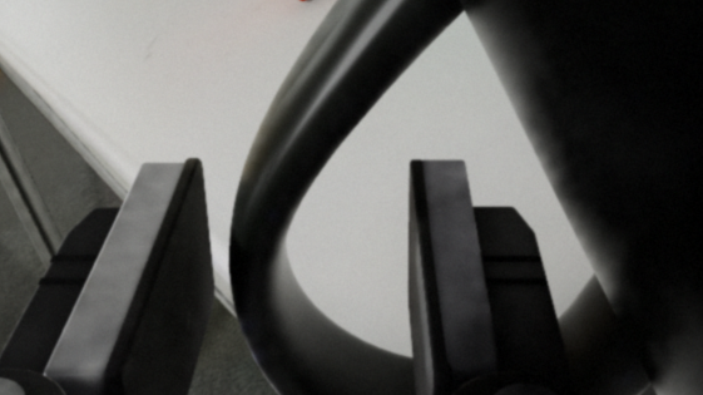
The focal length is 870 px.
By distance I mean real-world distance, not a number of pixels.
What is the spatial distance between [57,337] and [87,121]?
0.269m

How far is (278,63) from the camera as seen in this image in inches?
10.83

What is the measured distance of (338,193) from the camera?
20.0 centimetres

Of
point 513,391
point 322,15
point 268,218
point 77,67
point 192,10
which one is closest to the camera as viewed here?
point 513,391

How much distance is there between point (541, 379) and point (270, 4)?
0.271m

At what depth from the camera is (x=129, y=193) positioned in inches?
3.71

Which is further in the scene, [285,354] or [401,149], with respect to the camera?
[401,149]

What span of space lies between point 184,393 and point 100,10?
0.388 meters

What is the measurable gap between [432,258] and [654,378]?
2.8cm

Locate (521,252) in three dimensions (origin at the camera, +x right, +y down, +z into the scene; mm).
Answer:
(18, 6, 91)

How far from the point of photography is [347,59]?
0.249ft

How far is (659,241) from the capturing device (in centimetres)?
6.3

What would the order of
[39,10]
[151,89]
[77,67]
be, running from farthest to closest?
[39,10]
[77,67]
[151,89]

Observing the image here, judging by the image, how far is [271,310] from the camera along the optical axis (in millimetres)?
96

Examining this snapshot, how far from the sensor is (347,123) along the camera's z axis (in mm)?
79

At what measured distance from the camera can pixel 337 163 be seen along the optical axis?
8.27 inches

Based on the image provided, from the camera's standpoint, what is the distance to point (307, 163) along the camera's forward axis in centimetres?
8.2

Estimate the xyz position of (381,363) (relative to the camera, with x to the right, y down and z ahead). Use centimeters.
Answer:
(0.4, 2.2, 11.7)

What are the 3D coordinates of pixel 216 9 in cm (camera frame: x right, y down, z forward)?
(-5.5, -7.6, 35.0)

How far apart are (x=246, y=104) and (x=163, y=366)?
184mm

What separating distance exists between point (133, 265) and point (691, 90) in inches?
2.15

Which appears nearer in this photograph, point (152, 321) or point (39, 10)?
point (152, 321)

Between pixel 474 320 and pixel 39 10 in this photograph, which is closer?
pixel 474 320
